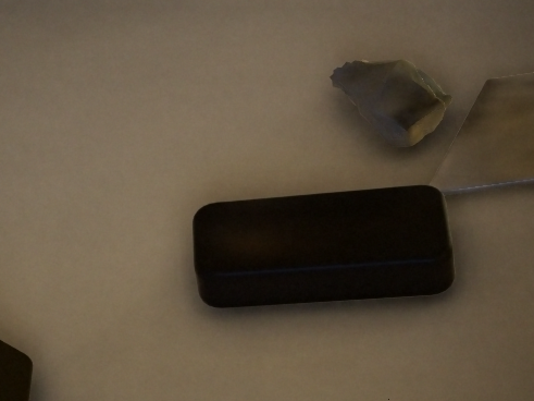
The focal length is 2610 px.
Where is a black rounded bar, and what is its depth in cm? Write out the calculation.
Position in the image: (405, 251)
Endpoints: (193, 259), (451, 238)
Apparent size = √((451 - 193)² + (259 - 238)²) = 259 px
Actual size ≈ 8.1 cm
Depth = focal length · actual size / apparent size = 2610 · 8.1 / 259 = 81.6 cm
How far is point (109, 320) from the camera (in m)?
0.827
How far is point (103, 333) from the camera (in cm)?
82.3
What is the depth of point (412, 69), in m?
0.870
